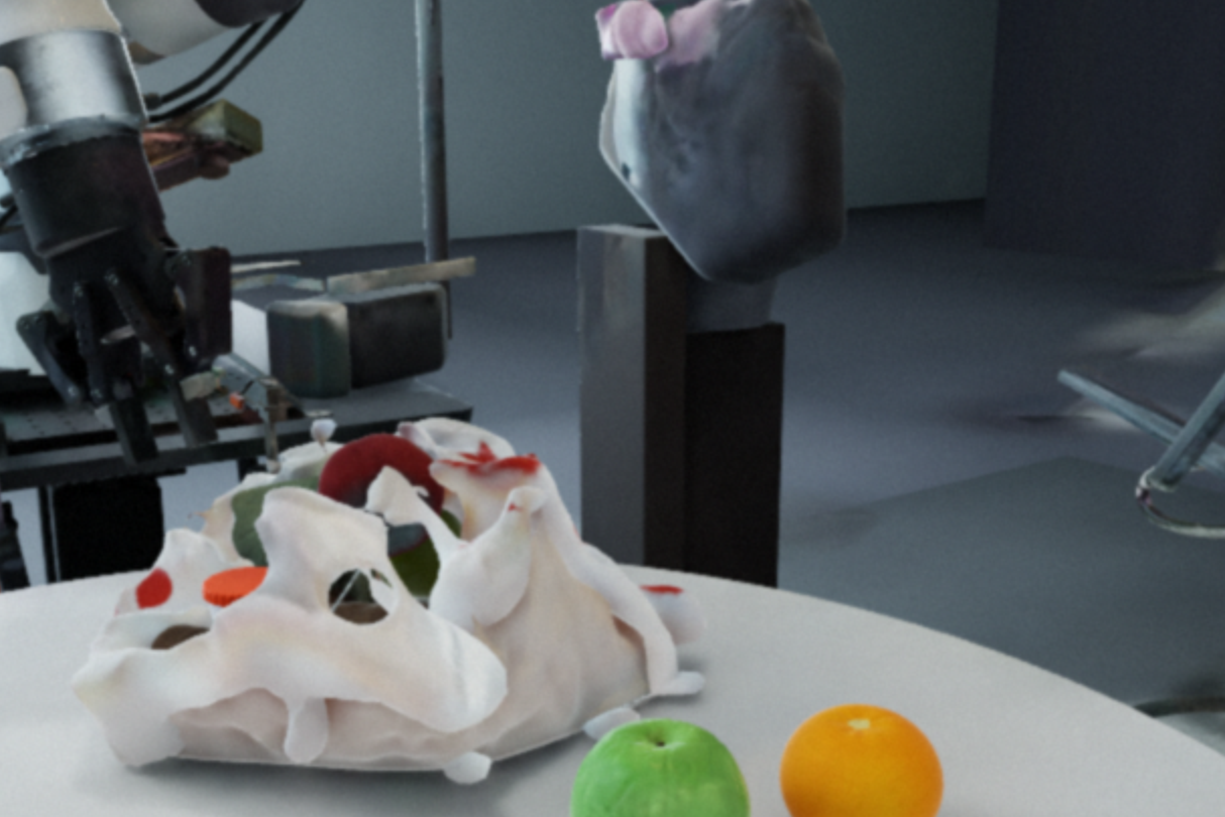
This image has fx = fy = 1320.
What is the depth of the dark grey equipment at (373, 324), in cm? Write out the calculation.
Physical span ≈ 11.0 cm
Edge pixels: (366, 272), (381, 383)
Span in pixels = √((381 − 366)² + (383 − 272)²) = 112 px
Depth = focal length × physical span / span in pixels = 1320 × 11.0 / 112 = 129.6 cm
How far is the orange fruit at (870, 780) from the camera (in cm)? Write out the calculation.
Physical span ≈ 7.2 cm
Edge pixels: (778, 780), (943, 780)
Span in pixels = 943 − 778 = 165 px
Depth = focal length × physical span / span in pixels = 1320 × 7.2 / 165 = 57.6 cm
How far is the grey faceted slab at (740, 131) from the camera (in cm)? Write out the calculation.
Physical span ≈ 35.3 cm
Edge pixels: (599, 136), (845, 128)
Span in pixels = √((845 − 599)² + (136 − 128)²) = 246 px
Depth = focal length × physical span / span in pixels = 1320 × 35.3 / 246 = 189.4 cm
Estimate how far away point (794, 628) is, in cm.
86.0
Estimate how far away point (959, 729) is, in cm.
71.9
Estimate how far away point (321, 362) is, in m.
1.212
